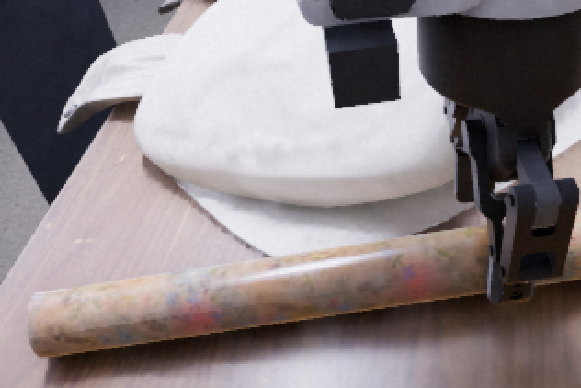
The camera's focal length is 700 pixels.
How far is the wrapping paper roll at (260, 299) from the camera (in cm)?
38.7
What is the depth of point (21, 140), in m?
1.045
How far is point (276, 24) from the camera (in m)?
0.502
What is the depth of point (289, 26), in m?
0.498
